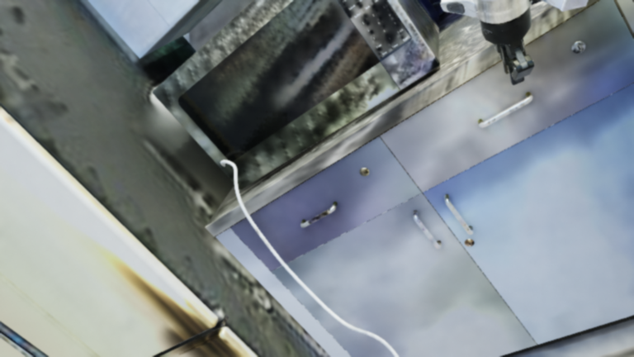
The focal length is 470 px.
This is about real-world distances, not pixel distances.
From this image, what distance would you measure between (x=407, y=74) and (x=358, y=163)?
0.223m

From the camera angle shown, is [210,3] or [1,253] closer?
[1,253]

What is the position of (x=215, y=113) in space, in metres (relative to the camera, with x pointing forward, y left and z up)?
(1.151, 0.252, 0.160)

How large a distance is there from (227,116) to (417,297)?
677 mm

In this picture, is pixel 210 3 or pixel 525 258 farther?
pixel 210 3

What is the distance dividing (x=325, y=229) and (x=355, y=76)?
392mm

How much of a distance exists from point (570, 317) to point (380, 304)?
0.471 m

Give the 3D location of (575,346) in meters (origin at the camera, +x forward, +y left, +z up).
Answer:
(1.275, -0.709, -0.461)

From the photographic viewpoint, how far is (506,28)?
0.701 metres

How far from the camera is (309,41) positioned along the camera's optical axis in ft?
3.289

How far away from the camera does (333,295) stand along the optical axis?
4.224ft

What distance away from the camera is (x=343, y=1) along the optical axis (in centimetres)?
94.3

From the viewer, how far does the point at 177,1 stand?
1244mm

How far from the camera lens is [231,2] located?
60.77 inches

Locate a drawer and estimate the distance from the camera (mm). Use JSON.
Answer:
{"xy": [428, 147], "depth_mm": 1011}

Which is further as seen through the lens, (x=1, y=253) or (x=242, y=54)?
(x=1, y=253)

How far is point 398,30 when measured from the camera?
3.106 feet

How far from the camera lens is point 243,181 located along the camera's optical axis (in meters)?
1.238
